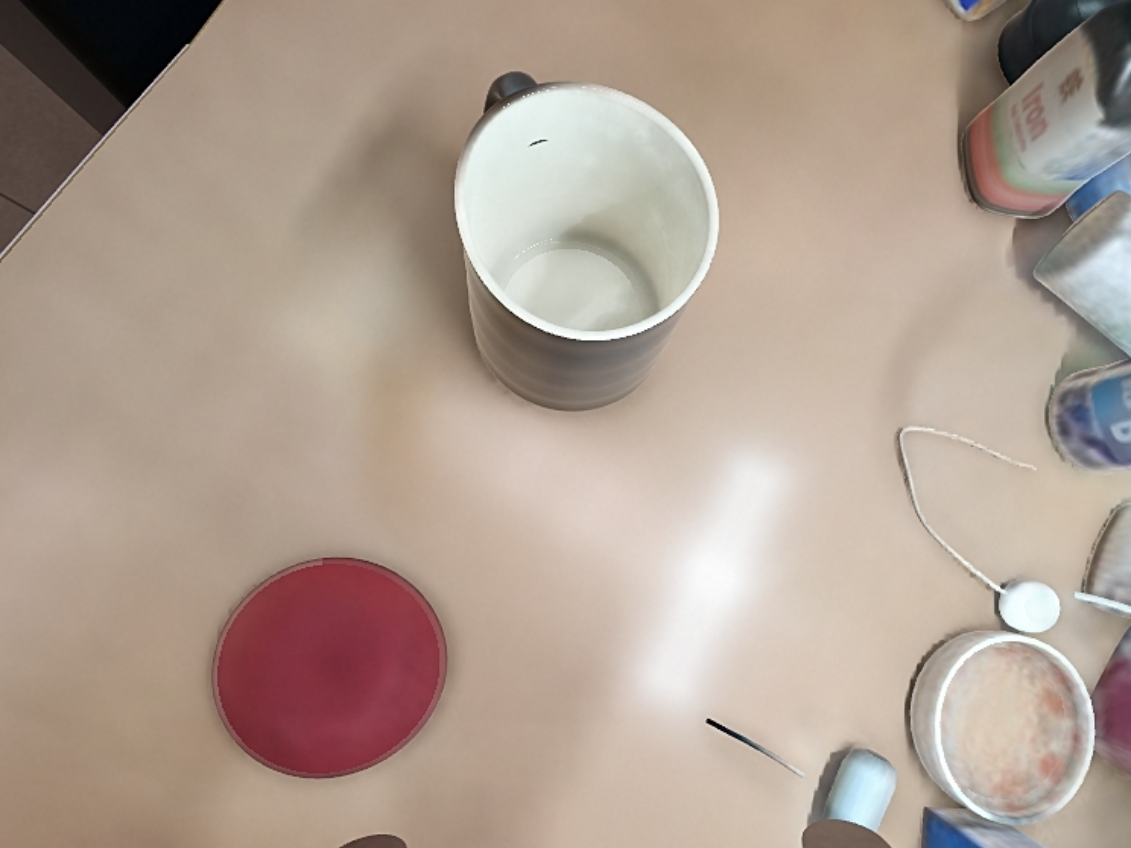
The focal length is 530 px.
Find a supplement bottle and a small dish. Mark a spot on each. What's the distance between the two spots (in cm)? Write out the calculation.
Supplement bottle: pixel (1051, 125), depth ≈ 26.2 cm
Small dish: pixel (1013, 695), depth ≈ 28.0 cm
Offset in the image plane ≈ 29.1 cm
Depth offset = 28.0 - 26.2 = 1.8 cm
Total distance = sqrt(offset in the image plane^2 + depth offset^2) = sqrt(29.1^2 + 1.8^2) = 29.2 cm
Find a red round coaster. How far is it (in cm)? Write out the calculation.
Location: (304, 711)
Opposite edges: (251, 591), (405, 745)
Size in pixels = sqrt((405 - 251)^2 + (745 - 591)^2) = 218 px
True size ≈ 9.5 cm
Distance from the camera = focal length * true size / size in pixels = 530 * 9.5 / 218 = 23.1 cm
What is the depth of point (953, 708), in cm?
27.3
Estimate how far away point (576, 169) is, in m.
0.216
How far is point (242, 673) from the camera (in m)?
0.227
